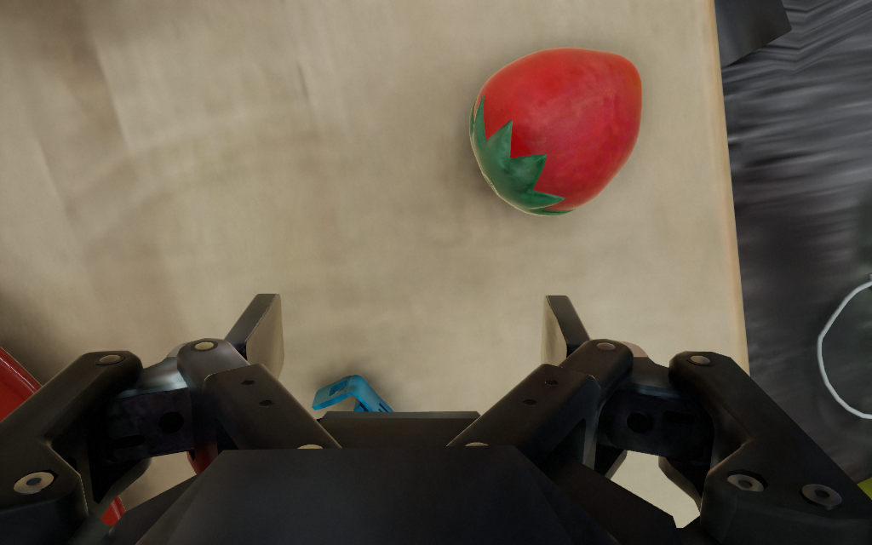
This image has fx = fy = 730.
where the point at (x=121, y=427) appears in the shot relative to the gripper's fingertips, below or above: below
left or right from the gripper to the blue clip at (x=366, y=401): left
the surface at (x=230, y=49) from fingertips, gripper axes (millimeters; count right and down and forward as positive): -55, -74, +29
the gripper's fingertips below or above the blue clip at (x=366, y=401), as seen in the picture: above
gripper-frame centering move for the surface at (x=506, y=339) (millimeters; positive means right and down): +30, +19
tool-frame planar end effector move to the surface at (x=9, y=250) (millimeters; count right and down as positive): -130, -12
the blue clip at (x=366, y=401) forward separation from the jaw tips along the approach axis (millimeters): 14
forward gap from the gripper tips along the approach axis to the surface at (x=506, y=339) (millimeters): 27
